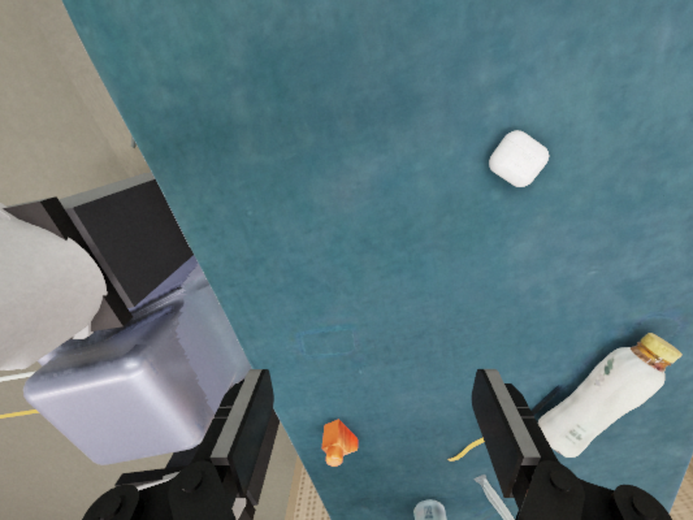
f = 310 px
**Question:** in the picture how much farther away the thin translucent strip @ (499, 505) is than the orange block @ (337, 430)
(A) 34 millimeters
(B) 48 millimeters
(C) 69 millimeters
(D) 98 millimeters
**Answer:** (D) 98 millimeters

**Question:** in the picture how much farther away the white bottle @ (606, 385) is than point (618, 139)
(A) 96 millimeters
(B) 15 millimeters
(C) 28 millimeters
(D) 51 millimeters
**Answer:** (A) 96 millimeters

**Question:** in the picture how much farther away point (316, 268) is than point (211, 94)
(A) 167 millimeters
(B) 39 millimeters
(C) 80 millimeters
(D) 347 millimeters
**Answer:** (C) 80 millimeters

**Question:** in the picture how much farther away point (360, 421) is than point (558, 274)
(A) 308 millimeters
(B) 673 millimeters
(C) 141 millimeters
(D) 1469 millimeters
**Answer:** (C) 141 millimeters

**Question:** What distance separates point (139, 113) from the camera?
(A) 327 millimeters
(B) 187 millimeters
**Answer:** (A) 327 millimeters

